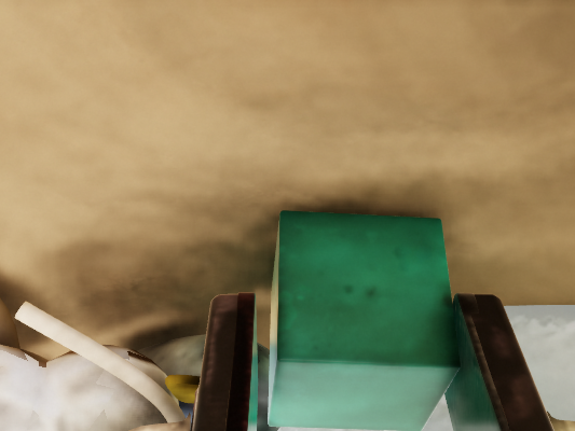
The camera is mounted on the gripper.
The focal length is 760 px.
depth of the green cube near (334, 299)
It's 0.13 metres away.
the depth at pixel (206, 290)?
Estimated at 0.16 metres.
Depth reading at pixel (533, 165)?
That's 0.12 metres.
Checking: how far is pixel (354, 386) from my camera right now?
It's roughly 0.13 metres from the lens.
